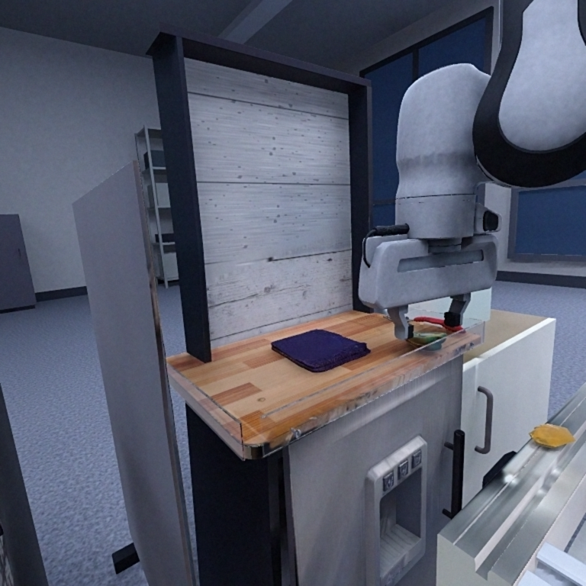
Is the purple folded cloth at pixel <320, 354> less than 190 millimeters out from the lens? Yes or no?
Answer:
No.
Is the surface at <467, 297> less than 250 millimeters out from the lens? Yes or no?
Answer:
No.
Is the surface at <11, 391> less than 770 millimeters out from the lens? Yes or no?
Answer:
No.
